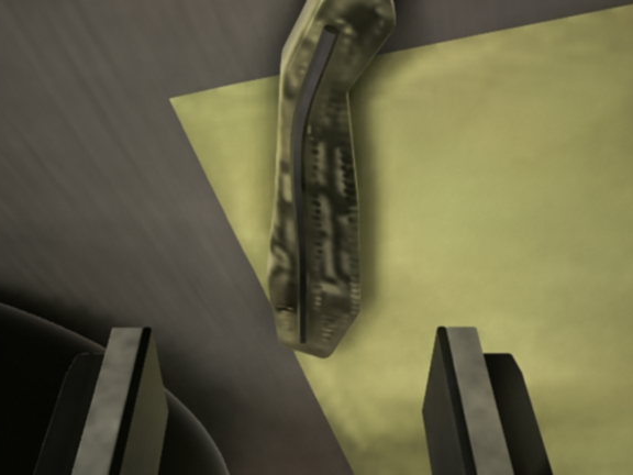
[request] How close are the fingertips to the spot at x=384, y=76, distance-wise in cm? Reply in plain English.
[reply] Around 6.3 centimetres to the spot at x=384, y=76.
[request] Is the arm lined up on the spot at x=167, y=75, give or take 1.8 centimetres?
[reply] no
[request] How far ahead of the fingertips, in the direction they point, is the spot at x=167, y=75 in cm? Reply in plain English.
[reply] 5.9 centimetres in the pointing direction.
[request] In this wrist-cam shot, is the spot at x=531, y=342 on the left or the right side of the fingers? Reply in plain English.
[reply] Right, as far as I can tell.
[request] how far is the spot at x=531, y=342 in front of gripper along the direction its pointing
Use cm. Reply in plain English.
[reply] 6.4 centimetres from the fingertips.
